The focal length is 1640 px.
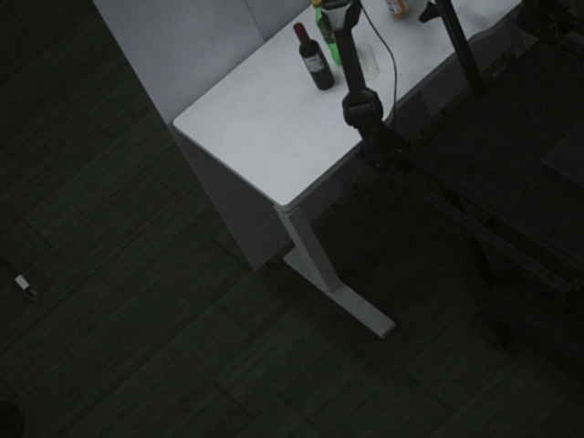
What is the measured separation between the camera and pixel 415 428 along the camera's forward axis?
480.9 cm

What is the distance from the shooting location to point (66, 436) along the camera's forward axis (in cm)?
529.6

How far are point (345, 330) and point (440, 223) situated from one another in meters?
0.48

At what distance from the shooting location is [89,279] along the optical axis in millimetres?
5738

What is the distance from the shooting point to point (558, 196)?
13.720ft

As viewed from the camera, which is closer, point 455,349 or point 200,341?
point 455,349

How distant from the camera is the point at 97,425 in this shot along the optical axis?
17.316 feet

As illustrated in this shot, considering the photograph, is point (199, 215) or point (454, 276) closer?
point (454, 276)

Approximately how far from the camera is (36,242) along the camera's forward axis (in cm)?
597.3

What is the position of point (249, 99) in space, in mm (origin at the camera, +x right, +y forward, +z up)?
(-126, 4865, 354)

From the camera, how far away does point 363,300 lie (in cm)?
517.0

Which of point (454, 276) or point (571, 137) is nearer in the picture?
point (571, 137)

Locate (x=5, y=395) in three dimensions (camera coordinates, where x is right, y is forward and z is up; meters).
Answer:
(-0.965, 5.519, -0.595)

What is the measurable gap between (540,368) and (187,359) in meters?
1.19

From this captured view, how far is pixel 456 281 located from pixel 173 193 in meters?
1.24

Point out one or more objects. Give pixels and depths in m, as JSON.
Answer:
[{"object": "wine bottle", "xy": [327, 81], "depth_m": 4.740}]

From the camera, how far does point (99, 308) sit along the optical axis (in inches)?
221.41

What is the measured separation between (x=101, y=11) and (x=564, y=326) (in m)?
1.56
